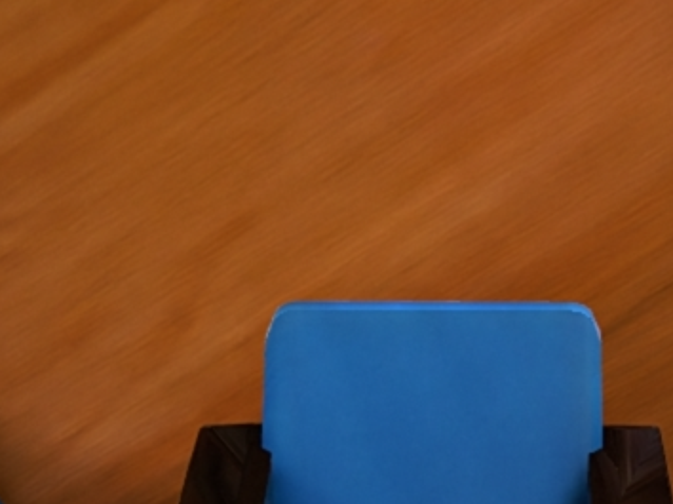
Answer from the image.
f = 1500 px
### which of the surface at (626, 31) and the blue block @ (461, 491) does the camera see from farther away
surface at (626, 31)

### Need depth of the surface at (649, 430) from the camera. In centimeters, please. Leave out the unit.
12.6

### From this vantage point, how far off is the surface at (419, 434)? In centimeters, please. Leave out the unit.
12.5

